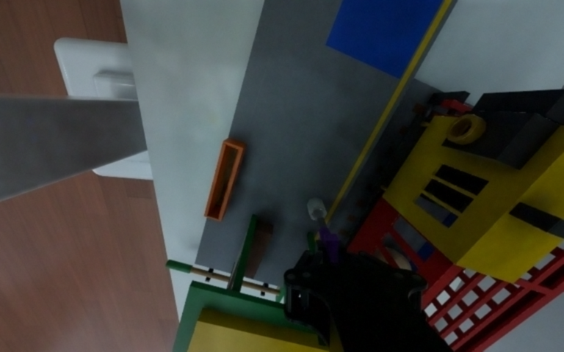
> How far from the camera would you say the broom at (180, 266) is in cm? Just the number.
32.0
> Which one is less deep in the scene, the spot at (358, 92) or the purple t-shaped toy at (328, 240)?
purple t-shaped toy at (328, 240)
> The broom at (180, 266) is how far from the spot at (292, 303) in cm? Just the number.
28.5
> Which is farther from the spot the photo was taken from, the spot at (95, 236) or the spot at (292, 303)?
spot at (95, 236)
